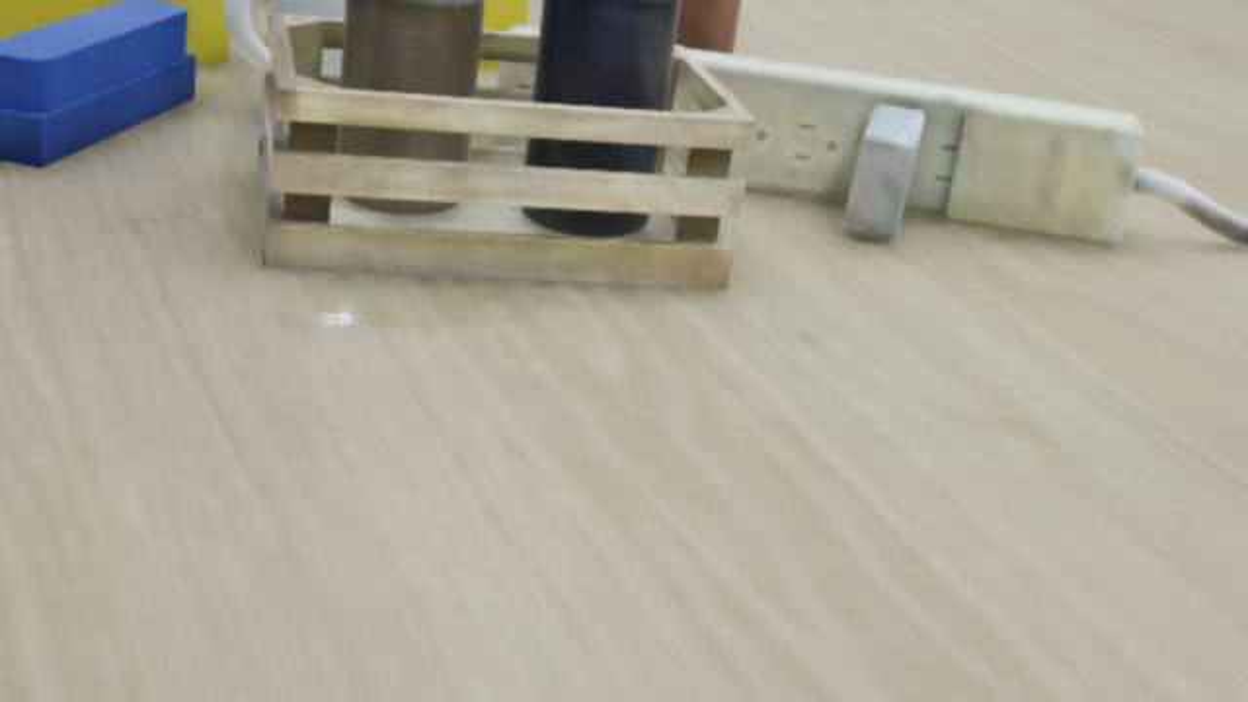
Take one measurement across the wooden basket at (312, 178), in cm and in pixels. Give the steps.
True size ~ 16.2 cm
Edge pixels: (259, 139), (740, 176)
Size in the image = sqrt((740 - 259)**2 + (176 - 139)**2) = 482 px
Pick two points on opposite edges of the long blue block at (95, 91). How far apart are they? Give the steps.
True size ~ 5.0 cm
Edge pixels: (72, 17), (110, 136)
Size in the image = sqrt((110 - 72)**2 + (136 - 17)**2) = 125 px
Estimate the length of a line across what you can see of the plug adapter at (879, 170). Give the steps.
True size ~ 2.1 cm
Edge pixels: (856, 165), (910, 177)
Size in the image = sqrt((910 - 856)**2 + (177 - 165)**2) = 55 px
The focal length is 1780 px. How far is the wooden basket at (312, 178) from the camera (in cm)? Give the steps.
Distance from the camera = focal length * true size / size in the image = 1780 * 16.2 / 482 = 59.8 cm
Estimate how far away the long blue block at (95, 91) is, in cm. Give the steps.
Distance from the camera = focal length * true size / size in the image = 1780 * 5.0 / 125 = 71.2 cm
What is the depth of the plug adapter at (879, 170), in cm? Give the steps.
Distance from the camera = focal length * true size / size in the image = 1780 * 2.1 / 55 = 68.0 cm
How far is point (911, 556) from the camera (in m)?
0.45
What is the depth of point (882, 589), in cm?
42.8
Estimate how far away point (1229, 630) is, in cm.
43.0
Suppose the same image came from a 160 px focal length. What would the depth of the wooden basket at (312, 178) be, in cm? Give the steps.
Distance from the camera = focal length * true size / size in the image = 160 * 16.2 / 482 = 5.4 cm
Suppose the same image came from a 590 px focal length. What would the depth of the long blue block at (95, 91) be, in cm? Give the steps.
Distance from the camera = focal length * true size / size in the image = 590 * 5.0 / 125 = 23.6 cm
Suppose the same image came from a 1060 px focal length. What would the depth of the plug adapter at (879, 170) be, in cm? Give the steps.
Distance from the camera = focal length * true size / size in the image = 1060 * 2.1 / 55 = 40.5 cm
